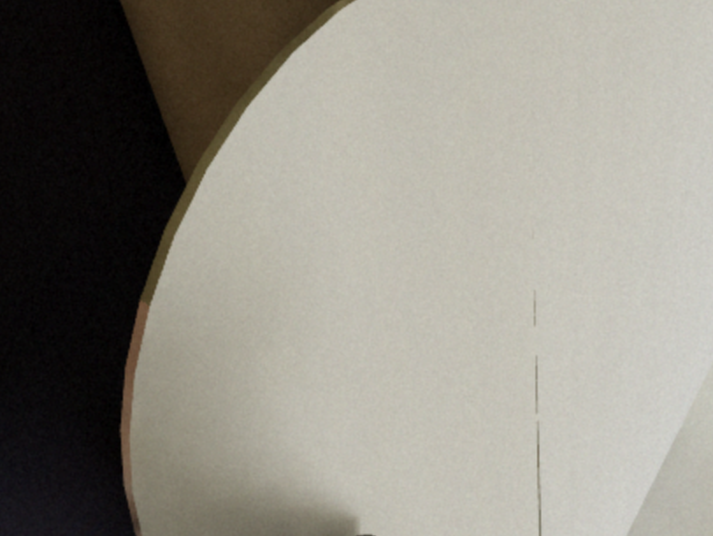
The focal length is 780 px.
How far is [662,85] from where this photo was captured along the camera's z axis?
0.487 feet

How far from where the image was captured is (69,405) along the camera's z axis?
5.86 inches

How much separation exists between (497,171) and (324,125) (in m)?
0.032

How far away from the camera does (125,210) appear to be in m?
0.150

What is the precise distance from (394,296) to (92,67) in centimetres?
7.5

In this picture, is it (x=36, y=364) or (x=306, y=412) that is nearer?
(x=306, y=412)

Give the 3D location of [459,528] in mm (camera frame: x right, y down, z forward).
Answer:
(18, 44, 130)

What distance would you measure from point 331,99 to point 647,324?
0.443 feet

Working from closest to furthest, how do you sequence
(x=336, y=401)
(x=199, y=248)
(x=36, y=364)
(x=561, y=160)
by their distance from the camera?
1. (x=199, y=248)
2. (x=336, y=401)
3. (x=561, y=160)
4. (x=36, y=364)

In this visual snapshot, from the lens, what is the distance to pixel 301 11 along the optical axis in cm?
11.4

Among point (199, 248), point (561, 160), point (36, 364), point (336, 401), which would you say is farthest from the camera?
point (36, 364)

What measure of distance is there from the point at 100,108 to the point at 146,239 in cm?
2.7

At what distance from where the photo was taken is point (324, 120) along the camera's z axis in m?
0.078

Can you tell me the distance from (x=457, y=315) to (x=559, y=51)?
0.037 meters

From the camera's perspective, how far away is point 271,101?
0.073 metres

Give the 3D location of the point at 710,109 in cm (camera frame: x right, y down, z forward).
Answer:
(8.2, -3.6, 18.4)

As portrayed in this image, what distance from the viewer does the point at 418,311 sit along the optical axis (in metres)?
0.100

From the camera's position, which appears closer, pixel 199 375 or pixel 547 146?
pixel 199 375

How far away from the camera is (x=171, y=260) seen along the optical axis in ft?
0.230

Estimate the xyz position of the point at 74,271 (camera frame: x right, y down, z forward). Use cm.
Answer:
(-5.1, 0.1, 14.4)

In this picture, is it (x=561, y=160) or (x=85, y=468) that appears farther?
(x=85, y=468)

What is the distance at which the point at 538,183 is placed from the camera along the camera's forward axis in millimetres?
111

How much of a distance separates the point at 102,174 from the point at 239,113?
0.081m
